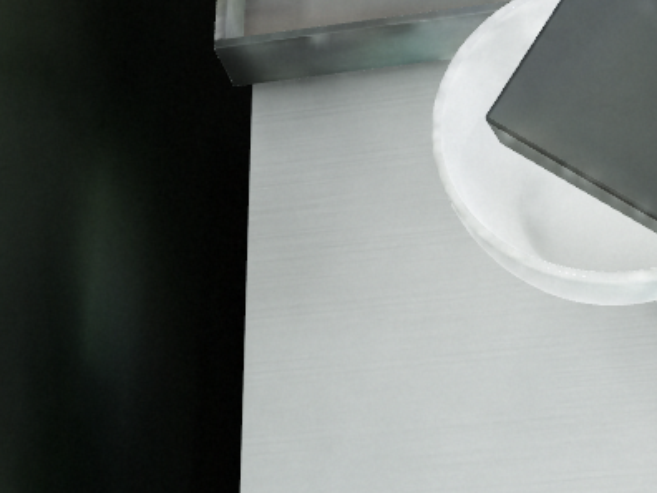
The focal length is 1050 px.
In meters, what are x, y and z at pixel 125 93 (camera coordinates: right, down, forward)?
(-0.114, -0.086, 0.601)

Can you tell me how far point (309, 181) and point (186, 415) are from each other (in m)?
0.17

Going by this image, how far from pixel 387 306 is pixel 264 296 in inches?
2.53

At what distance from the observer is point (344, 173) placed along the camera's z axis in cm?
55.9

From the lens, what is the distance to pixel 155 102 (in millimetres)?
647

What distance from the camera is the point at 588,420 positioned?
46.9 centimetres

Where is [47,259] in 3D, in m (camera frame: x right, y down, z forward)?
(-0.128, 0.006, 0.487)

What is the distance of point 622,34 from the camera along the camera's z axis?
0.19m

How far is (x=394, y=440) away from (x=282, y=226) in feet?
0.43

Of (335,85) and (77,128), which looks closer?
(77,128)

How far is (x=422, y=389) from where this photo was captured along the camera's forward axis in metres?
0.49

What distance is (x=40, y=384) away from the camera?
1.535ft

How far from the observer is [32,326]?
0.47 metres

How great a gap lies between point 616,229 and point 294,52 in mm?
224

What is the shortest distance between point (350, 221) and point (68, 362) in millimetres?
156

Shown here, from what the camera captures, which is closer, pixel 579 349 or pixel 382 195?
pixel 579 349

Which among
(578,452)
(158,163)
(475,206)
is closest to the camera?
(475,206)

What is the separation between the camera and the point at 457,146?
399 mm

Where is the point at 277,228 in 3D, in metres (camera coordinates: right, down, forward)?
(-0.026, -0.009, 0.553)

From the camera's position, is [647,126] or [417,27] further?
[417,27]

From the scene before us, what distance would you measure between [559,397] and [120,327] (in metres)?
0.23

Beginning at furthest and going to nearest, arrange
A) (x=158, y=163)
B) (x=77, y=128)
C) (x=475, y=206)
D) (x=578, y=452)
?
(x=158, y=163)
(x=77, y=128)
(x=578, y=452)
(x=475, y=206)

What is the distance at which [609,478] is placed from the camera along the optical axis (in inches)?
17.91
